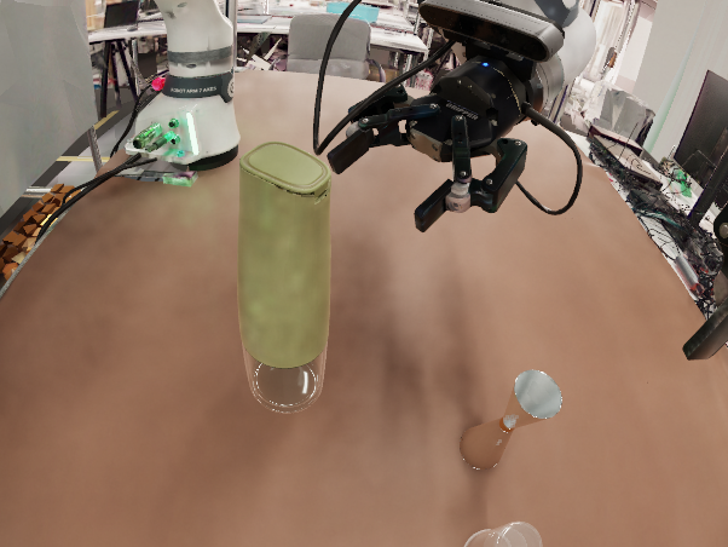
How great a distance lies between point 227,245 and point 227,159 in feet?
0.773

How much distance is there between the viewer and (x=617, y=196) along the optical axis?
2.769 ft

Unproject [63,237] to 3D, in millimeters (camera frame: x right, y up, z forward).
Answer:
(-460, 55, 452)

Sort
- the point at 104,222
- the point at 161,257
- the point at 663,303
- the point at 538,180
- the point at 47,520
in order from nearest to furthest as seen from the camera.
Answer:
the point at 47,520, the point at 161,257, the point at 104,222, the point at 663,303, the point at 538,180

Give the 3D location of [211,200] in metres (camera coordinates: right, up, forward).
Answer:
(-0.242, 0.116, 0.559)

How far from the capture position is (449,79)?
0.917 ft

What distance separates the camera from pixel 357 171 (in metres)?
0.681

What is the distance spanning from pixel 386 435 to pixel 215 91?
554mm

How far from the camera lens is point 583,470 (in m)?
0.323

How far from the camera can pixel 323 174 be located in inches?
8.03

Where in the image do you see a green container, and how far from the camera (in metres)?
(300,271), 0.222 metres

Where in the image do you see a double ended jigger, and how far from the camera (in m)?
[529, 387], 0.281 m

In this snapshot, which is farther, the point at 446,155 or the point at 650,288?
the point at 650,288

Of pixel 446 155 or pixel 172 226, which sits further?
pixel 172 226

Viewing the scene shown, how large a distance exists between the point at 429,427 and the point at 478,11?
0.369m

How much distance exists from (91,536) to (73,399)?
14.4cm

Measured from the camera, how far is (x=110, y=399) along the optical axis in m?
0.307

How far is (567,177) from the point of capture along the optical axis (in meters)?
0.850

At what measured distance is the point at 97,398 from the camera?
0.304m
